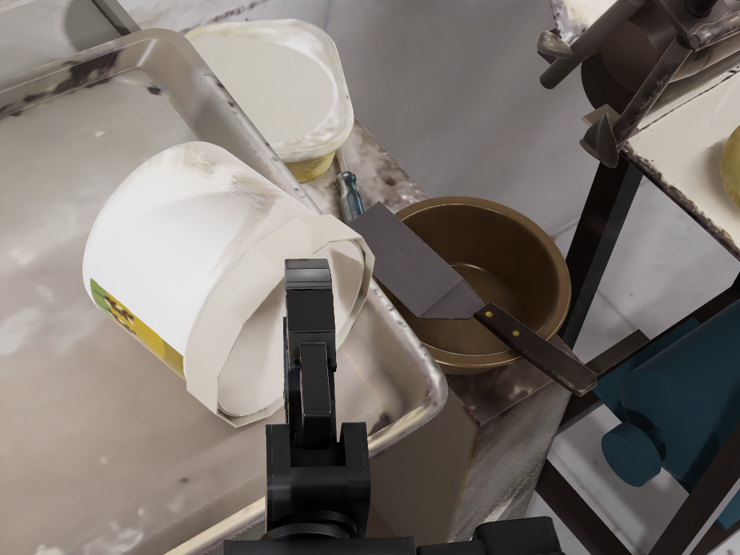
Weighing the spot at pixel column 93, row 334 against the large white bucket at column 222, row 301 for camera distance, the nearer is the large white bucket at column 222, row 301.
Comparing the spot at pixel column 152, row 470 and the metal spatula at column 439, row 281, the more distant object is the metal spatula at column 439, row 281.
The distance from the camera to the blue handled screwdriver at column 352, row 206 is 112.1 cm.
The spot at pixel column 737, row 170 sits 112.2 cm from the camera.
